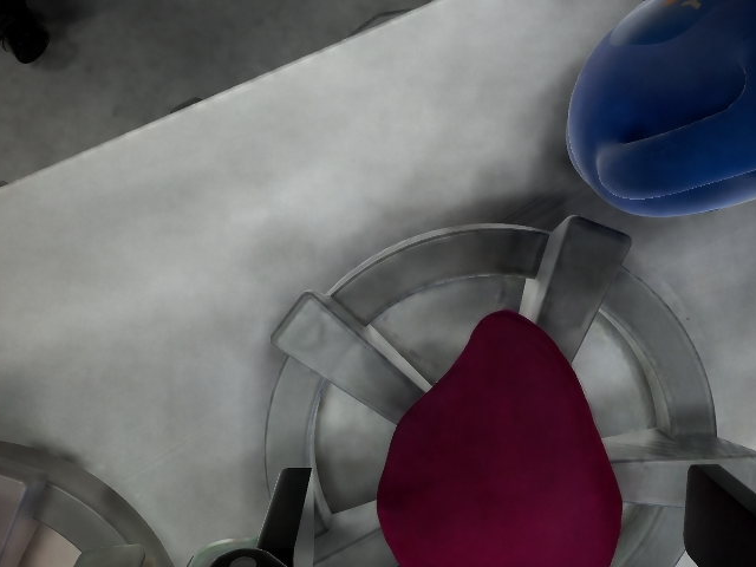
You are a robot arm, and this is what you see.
### How should I move, left or right, to get my gripper in line with the spot at pixel (656, 404)?
Right

### How should I move, left or right, to get my gripper in line with the spot at pixel (33, 310)?
Left

### How should I move, left or right, to get my gripper in line with the spot at pixel (225, 313)?
Left

### The spot at pixel (225, 313): still ahead of the fingertips after they advance 0.01 meters in the direction they face?
Yes

### From the fingertips, how far forward (along the gripper axis) is the spot at pixel (33, 310)?
0.036 meters

### Robot self-check: advance 0.064 meters in gripper direction; still short of the spot at pixel (656, 404)?
No

